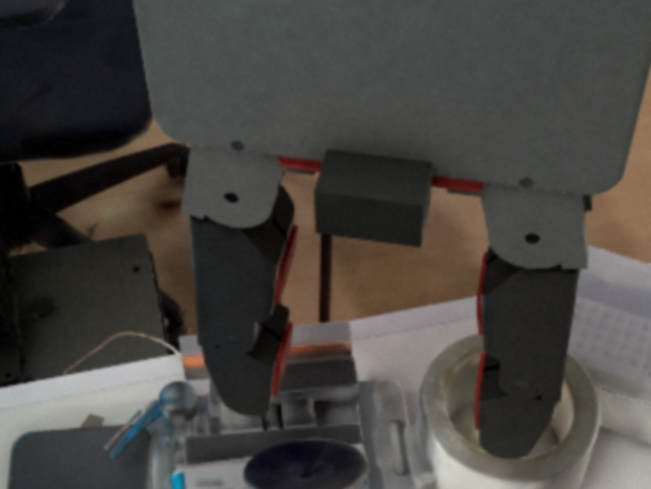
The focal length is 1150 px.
Between point x=438, y=371 and point x=379, y=72, which is at greater depth? Use a full sentence.
Answer: Of point x=438, y=371 and point x=379, y=72, the one farther from the camera is point x=438, y=371.
Between the tape roll @ x=454, y=457 and point x=255, y=366, which is at greater depth? Use a full sentence.
Answer: Of the tape roll @ x=454, y=457 and point x=255, y=366, the one farther from the camera is the tape roll @ x=454, y=457.
Between point x=529, y=468 and point x=205, y=42, which is at greater depth? Use a full sentence.
Answer: Of point x=529, y=468 and point x=205, y=42, the one farther from the camera is point x=529, y=468.
Between point x=641, y=25 and point x=347, y=412, which is at greater depth? Use a full sentence.
Answer: Of point x=641, y=25 and point x=347, y=412, the one farther from the camera is point x=347, y=412.
How far is point x=205, y=42 from the tape roll @ x=454, y=457? Report lengths in inches. Roughly is fine. Use a full sentence.
Answer: The distance of point x=205, y=42 from the tape roll @ x=454, y=457 is about 13 inches.
Tell me how far it is between point x=641, y=25 and point x=255, y=366. Report lengths in inches. Roughly is fine. Tell me briefly.
Answer: The Euclidean distance from point x=641, y=25 to point x=255, y=366 measures 10 inches.
what is distance between point x=347, y=412 and point x=379, y=72
Report lengths in inches. Roughly is fine. Tell me briefly.
Answer: The distance from point x=347, y=412 to point x=379, y=72 is 12 inches.
